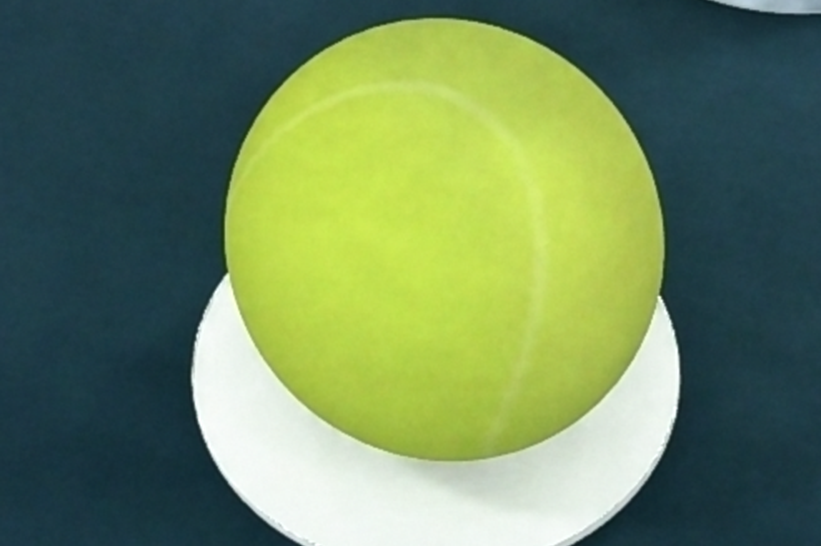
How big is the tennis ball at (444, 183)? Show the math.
True span ≈ 6.2 cm
Opposite edges: (444, 18), (444, 461)
Span in pixels = 461 - 18 = 443 px
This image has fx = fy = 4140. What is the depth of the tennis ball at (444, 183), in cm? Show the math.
Depth = focal length * true span / span in pixels = 4140 * 6.2 / 443 = 57.9 cm
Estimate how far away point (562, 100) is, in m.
0.572
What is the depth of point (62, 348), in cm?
62.0
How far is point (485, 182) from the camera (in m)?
0.559
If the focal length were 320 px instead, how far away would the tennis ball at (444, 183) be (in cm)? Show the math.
Depth = focal length * true span / span in pixels = 320 * 6.2 / 443 = 4.5 cm
